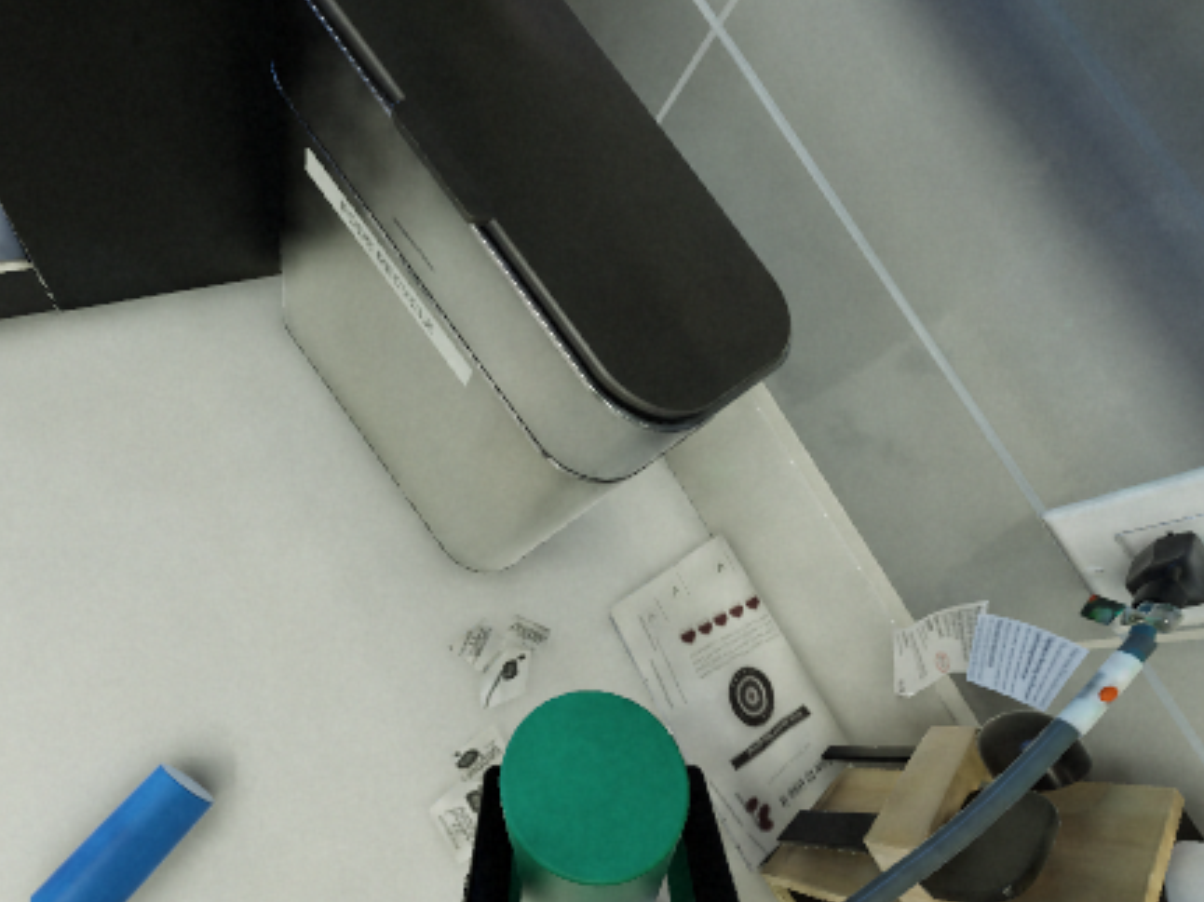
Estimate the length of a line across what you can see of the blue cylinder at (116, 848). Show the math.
True span ≈ 3.1 cm
Edge pixels: (95, 828), (147, 878)
Apparent span = √((147 − 95)² + (878 − 828)²) = 72 px
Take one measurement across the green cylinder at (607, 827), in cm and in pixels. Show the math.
True span ≈ 2.7 cm
Edge pixels: (505, 827), (683, 827)
Apparent span = 683 − 505 = 178 px
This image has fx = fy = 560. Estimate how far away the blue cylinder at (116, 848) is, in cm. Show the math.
Distance from the camera = focal length × true span ÷ apparent span = 560 × 3.1 ÷ 72 = 24.1 cm
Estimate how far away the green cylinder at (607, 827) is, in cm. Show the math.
Distance from the camera = focal length × true span ÷ apparent span = 560 × 2.7 ÷ 178 = 8.5 cm
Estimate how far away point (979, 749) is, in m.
0.316
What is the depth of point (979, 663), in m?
0.256
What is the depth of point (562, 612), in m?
0.391
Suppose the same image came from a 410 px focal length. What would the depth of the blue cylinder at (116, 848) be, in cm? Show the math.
Distance from the camera = focal length × true span ÷ apparent span = 410 × 3.1 ÷ 72 = 17.7 cm
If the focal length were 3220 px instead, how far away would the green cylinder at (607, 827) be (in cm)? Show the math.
Distance from the camera = focal length × true span ÷ apparent span = 3220 × 2.7 ÷ 178 = 48.8 cm
